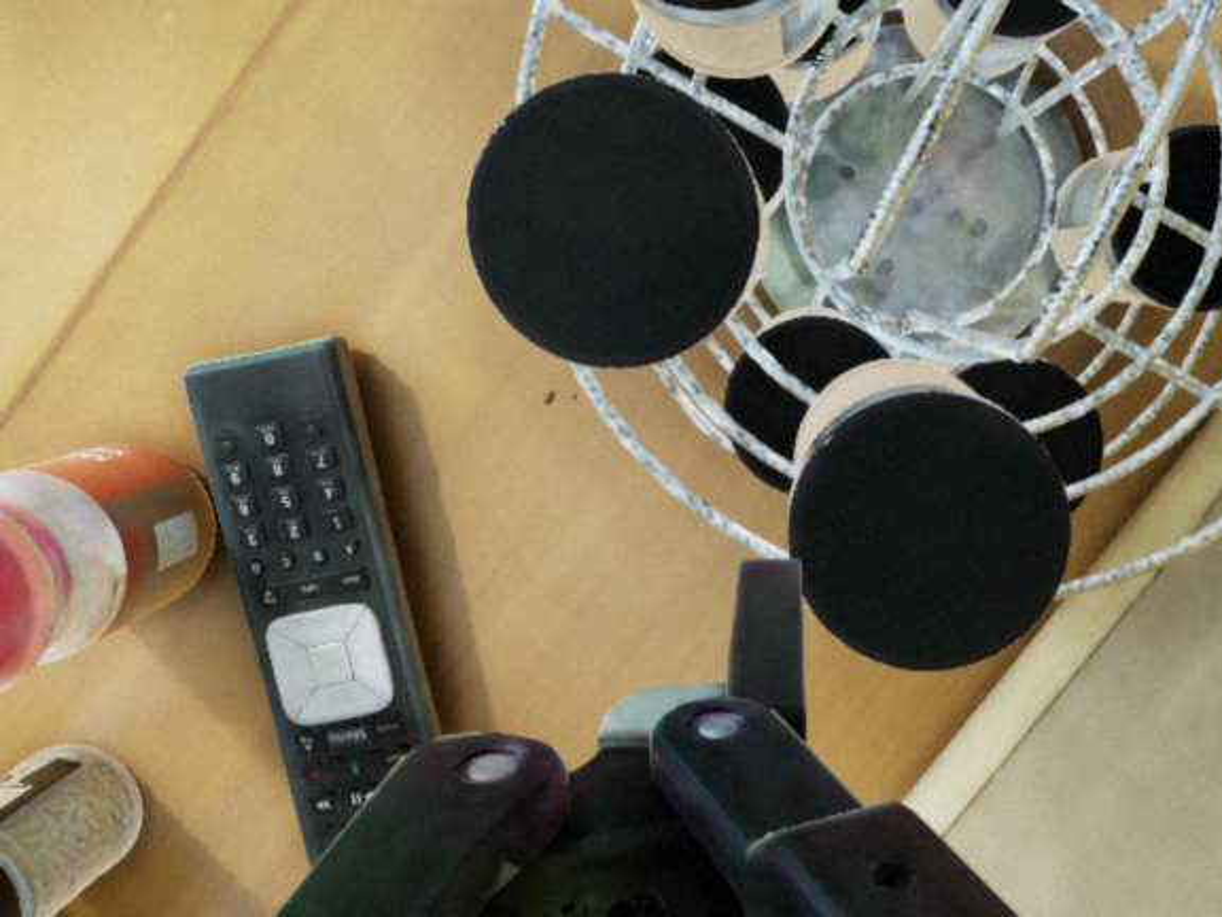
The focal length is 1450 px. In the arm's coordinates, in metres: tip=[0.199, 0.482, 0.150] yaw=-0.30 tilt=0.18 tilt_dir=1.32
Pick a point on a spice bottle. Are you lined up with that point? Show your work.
Spice bottle: at (47, 833)
Going straight down, the gripper lands at: (986, 537)
Offset right in the image ≈ -0.248 m
Offset up in the image ≈ -0.124 m
Image right, in the arm's axes = (cos(yaw), sin(yaw)) = (cos(-0.30), sin(-0.30)) = (0.955, -0.296)
Image up, in the arm's axes = (-sin(yaw), cos(yaw)) = (0.296, 0.955)
Move = offset right × image right + offset up × image up = -0.248 × (0.955, -0.296) + (-0.124) × (0.296, 0.955) = (-0.274, -0.045) m
Goal = tip + move = (0.199, 0.482) + (-0.274, -0.045) = (-0.075, 0.437) m
Distance to move = √((-0.274)² + (-0.045)²) = 0.278 m
Lined up (within 0.02 m)? 0.278 ≥ 0.02, so no
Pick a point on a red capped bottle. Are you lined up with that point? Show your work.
Red capped bottle: at (90, 510)
Going straight down, the gripper lands at: (986, 537)
Offset right in the image ≈ -0.220 m
Offset up in the image ≈ -0.025 m
Image right, in the arm's axes = (cos(yaw), sin(yaw)) = (cos(-0.30), sin(-0.30)) = (0.955, -0.296)
Image up, in the arm's axes = (-sin(yaw), cos(yaw)) = (0.296, 0.955)
Move = offset right × image right + offset up × image up = -0.220 × (0.955, -0.296) + (-0.025) × (0.296, 0.955) = (-0.217, 0.041) m
Goal = tip + move = (0.199, 0.482) + (-0.217, 0.041) = (-0.018, 0.523) m
Distance to move = √((-0.217)² + 0.041²) = 0.221 m
Lined up (within 0.02 m)? 0.221 ≥ 0.02, so no
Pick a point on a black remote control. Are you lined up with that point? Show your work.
Black remote control: at (332, 563)
Going straight down, the gripper lands at: (986, 537)
Offset right in the image ≈ -0.170 m
Offset up in the image ≈ -0.049 m
Image right, in the arm's axes = (cos(yaw), sin(yaw)) = (cos(-0.30), sin(-0.30)) = (0.955, -0.296)
Image up, in the arm's axes = (-sin(yaw), cos(yaw)) = (0.296, 0.955)
Move = offset right × image right + offset up × image up = -0.170 × (0.955, -0.296) + (-0.049) × (0.296, 0.955) = (-0.177, 0.004) m
Goal = tip + move = (0.199, 0.482) + (-0.177, 0.004) = (0.022, 0.486) m
Distance to move = √((-0.177)² + 0.004²) = 0.177 m
Lined up (within 0.02 m)? 0.177 ≥ 0.02, so no
